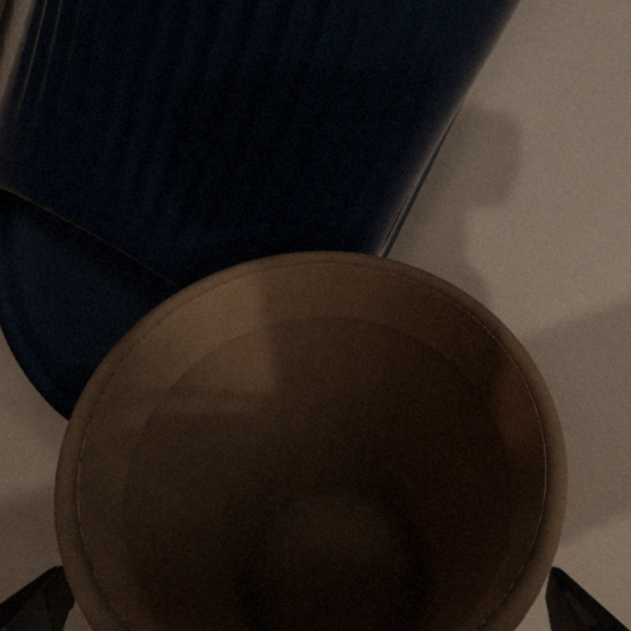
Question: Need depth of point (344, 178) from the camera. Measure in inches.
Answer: 4.6 inches.

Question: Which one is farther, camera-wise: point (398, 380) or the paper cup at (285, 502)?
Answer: The paper cup at (285, 502).

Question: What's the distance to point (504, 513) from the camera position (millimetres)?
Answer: 102 millimetres.

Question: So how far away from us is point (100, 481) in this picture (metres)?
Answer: 0.096 metres.

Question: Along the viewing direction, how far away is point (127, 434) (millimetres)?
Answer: 106 millimetres.

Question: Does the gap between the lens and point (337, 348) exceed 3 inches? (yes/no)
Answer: Yes.

